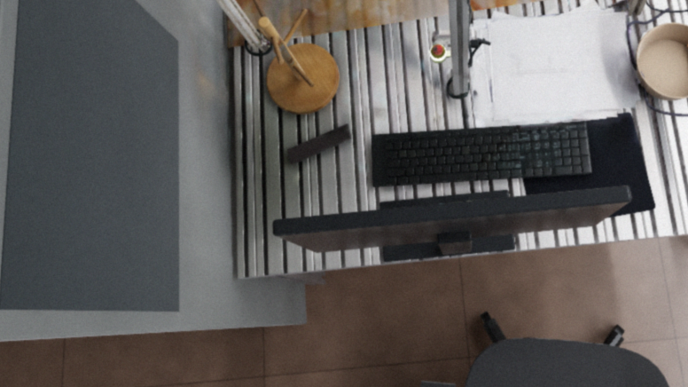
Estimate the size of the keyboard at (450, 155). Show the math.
Physical span: about 45.7 cm
Opposite edges: (371, 161), (589, 147)
Span in the image = sqrt((589 - 371)^2 + (161 - 147)^2) = 218 px
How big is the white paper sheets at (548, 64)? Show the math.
Physical span: about 29.8 cm
Opposite edges: (492, 69), (630, 59)
Span in the image = sqrt((630 - 492)^2 + (69 - 59)^2) = 138 px
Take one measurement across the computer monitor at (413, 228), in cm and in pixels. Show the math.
Physical span: about 53.1 cm
Opposite edges: (287, 241), (619, 209)
Span in the image = sqrt((619 - 287)^2 + (241 - 209)^2) = 334 px
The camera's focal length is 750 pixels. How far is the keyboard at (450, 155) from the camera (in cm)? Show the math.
Depth = focal length * physical span / span in the image = 750 * 45.7 / 218 = 157.2 cm
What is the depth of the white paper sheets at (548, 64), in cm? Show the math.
Depth = focal length * physical span / span in the image = 750 * 29.8 / 138 = 162.0 cm
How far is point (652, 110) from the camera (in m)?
1.614
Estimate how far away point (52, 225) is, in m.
0.882
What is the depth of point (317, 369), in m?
2.189
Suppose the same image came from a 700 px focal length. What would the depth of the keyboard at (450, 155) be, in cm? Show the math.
Depth = focal length * physical span / span in the image = 700 * 45.7 / 218 = 146.7 cm
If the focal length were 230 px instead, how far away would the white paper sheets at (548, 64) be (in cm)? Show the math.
Depth = focal length * physical span / span in the image = 230 * 29.8 / 138 = 49.7 cm
